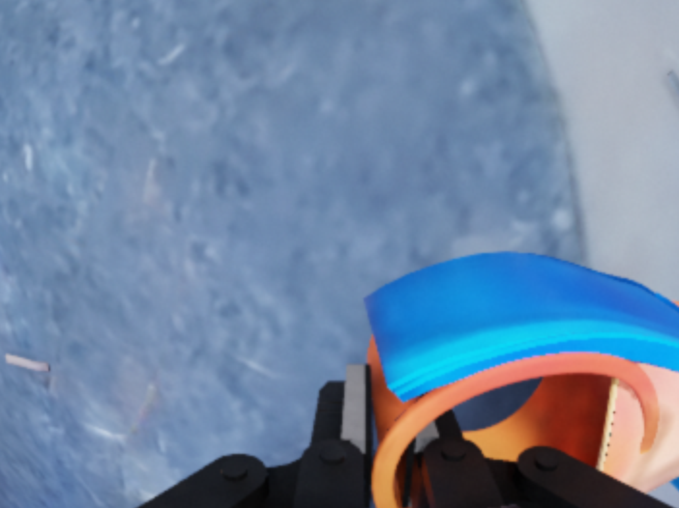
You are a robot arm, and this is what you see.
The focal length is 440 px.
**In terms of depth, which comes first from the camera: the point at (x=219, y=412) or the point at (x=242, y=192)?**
The point at (x=242, y=192) is closer to the camera.

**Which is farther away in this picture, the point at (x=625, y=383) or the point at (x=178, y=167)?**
The point at (x=178, y=167) is further.

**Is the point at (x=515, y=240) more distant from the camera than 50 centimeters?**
no

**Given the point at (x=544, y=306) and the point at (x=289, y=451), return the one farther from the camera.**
The point at (x=289, y=451) is farther.

